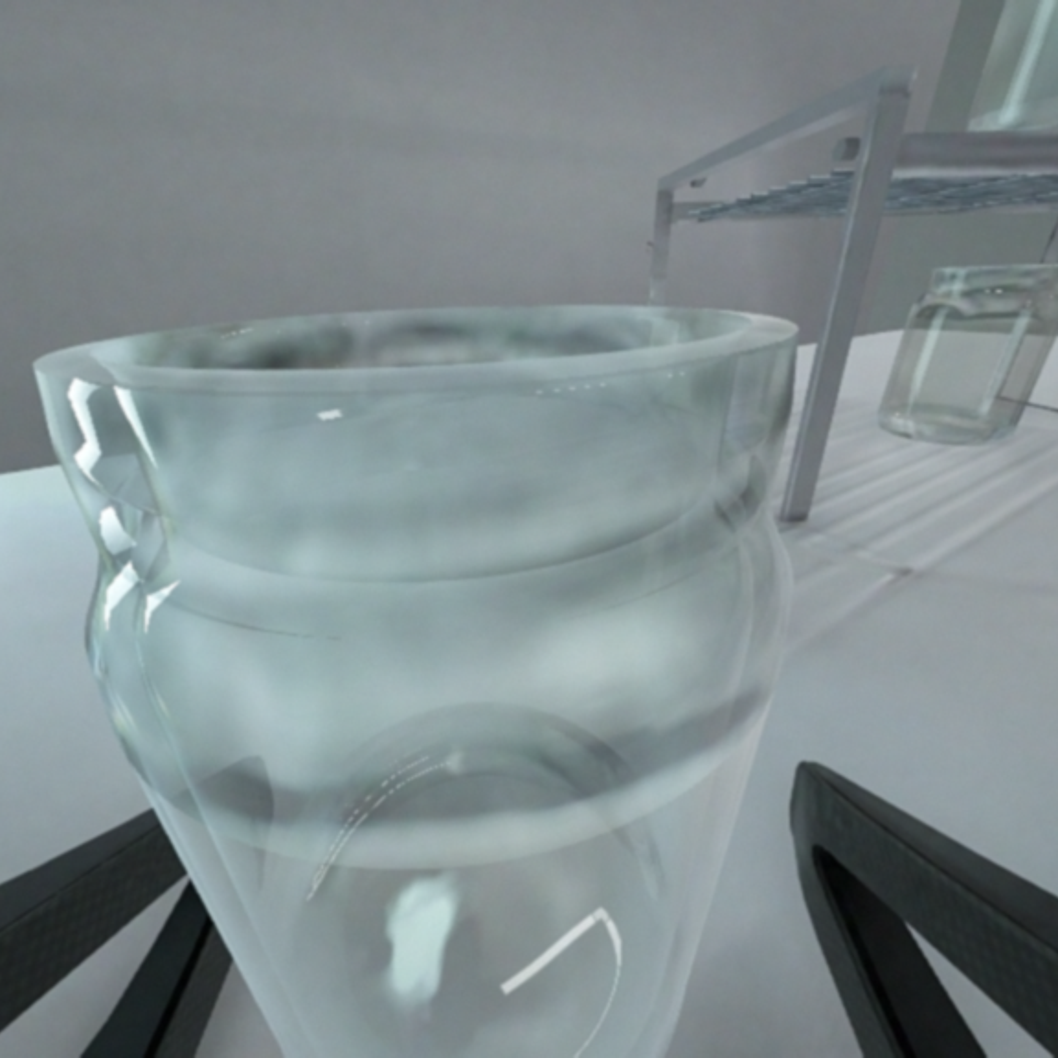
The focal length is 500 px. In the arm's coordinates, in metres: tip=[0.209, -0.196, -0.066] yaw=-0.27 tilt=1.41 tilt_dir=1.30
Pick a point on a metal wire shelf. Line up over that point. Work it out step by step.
Metal wire shelf: pixel (968, 160)
Spot straight below the gripper: (516, 865)
Offset right in the picture ≈ 0.169 m
Offset up in the picture ≈ 0.183 m
Picture right, in the arm's axes = (cos(yaw), sin(yaw)) = (cos(-0.27), sin(-0.27)) = (0.964, -0.267)
Picture up, in the arm's axes = (-sin(yaw), cos(yaw)) = (0.267, 0.964)
Move = offset right × picture right + offset up × picture up = 0.169 × (0.964, -0.267) + 0.183 × (0.267, 0.964) = (0.212, 0.131) m
New position = tip + move = (0.209, -0.196) + (0.212, 0.131) = (0.421, -0.065) m
Distance to move = √(0.212² + 0.131²) = 0.249 m
Lined up before moving (within 0.02 m)? 0.249 ≥ 0.02, so no
